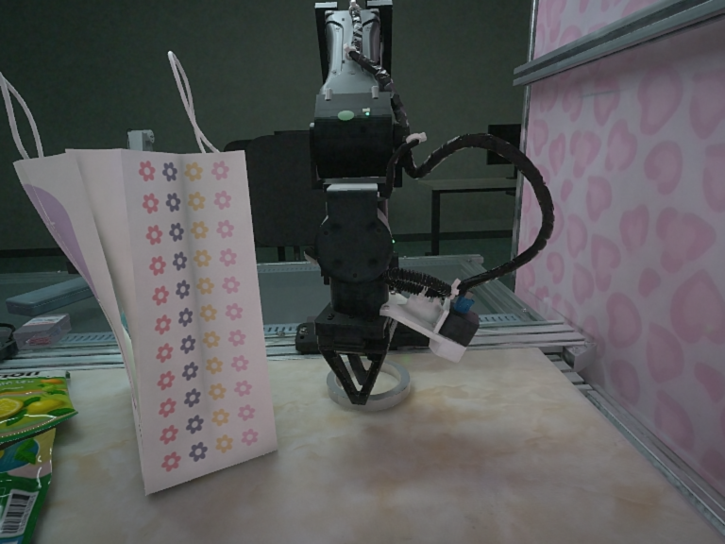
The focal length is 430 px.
How far away does the yellow green snack bag at pixel column 44, row 399 sit from the point where this was shot?

45.6 centimetres

please estimate depth for the white paper bag at pixel column 141, row 229

31.5 centimetres

Could you check which is nearer to the camera, the surface at column 264, row 210 or the surface at column 667, row 392?

The surface at column 667, row 392

Could you tell me how far apart the white paper bag at pixel column 141, row 229 and the surface at column 264, row 210 really are?

189.2 centimetres

Would the surface at column 641, row 487 be more than 60 centimetres from the camera in this shot? (Y/N)

N

What is the direct line distance between the surface at column 667, row 392 and the yellow green snack bag at pixel column 44, row 399?

67.7 centimetres

depth from camera for the surface at column 574, row 348

57.4 centimetres

Let me know the depth of the surface at column 660, row 291.

47.8 centimetres

